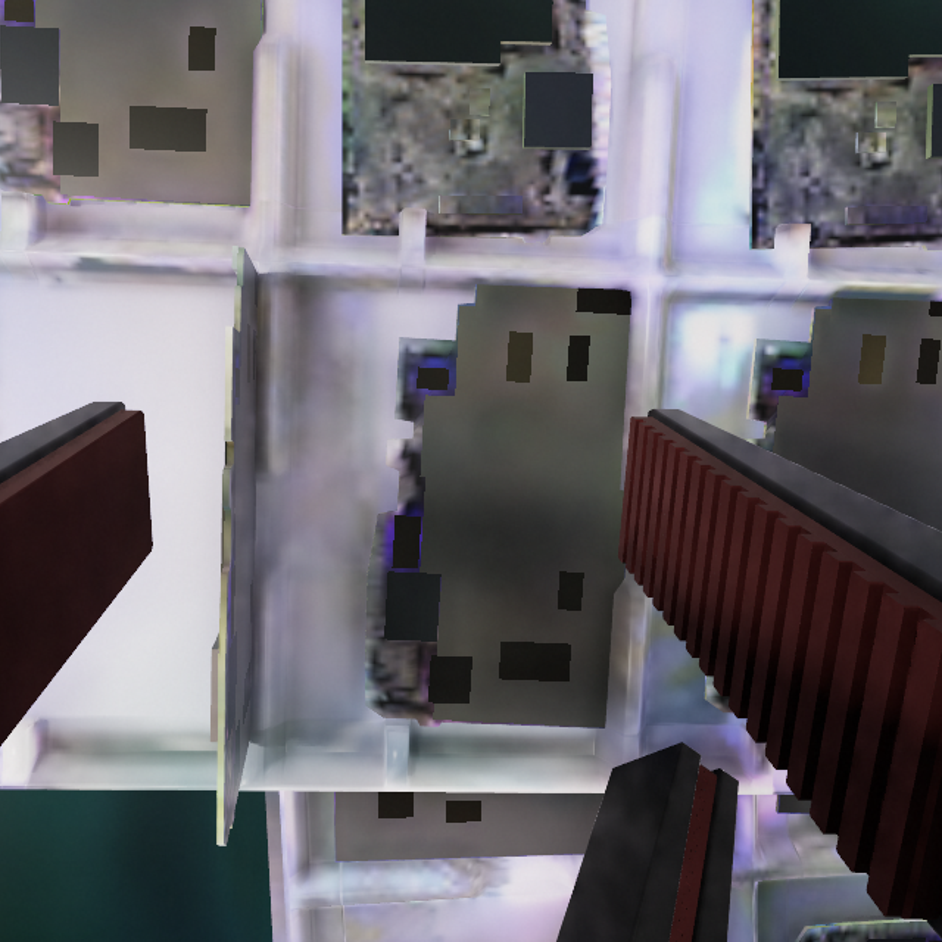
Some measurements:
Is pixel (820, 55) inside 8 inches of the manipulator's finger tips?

Yes.

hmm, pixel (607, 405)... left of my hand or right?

Should be right.

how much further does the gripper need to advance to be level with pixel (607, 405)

Estimated 5.0 centimetres.

